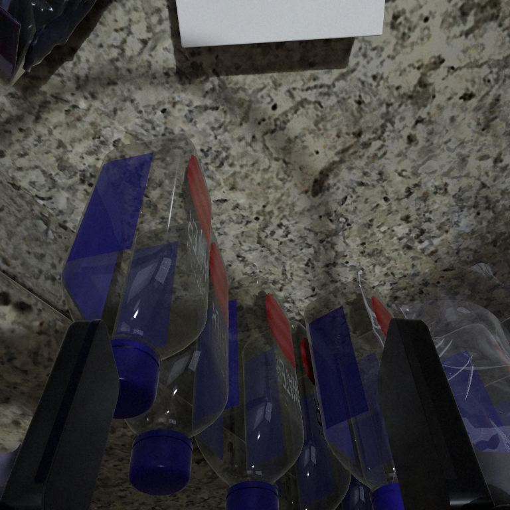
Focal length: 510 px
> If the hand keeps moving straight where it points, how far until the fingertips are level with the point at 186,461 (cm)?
Roughly 6.4 centimeters
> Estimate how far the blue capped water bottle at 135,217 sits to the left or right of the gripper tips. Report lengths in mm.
Left by 58 millimeters
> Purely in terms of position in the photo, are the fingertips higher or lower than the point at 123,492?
Higher
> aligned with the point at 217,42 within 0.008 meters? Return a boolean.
False
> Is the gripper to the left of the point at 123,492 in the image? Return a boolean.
False
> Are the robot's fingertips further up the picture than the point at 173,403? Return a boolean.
True
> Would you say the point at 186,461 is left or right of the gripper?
Left
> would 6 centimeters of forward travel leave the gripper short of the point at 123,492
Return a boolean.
True
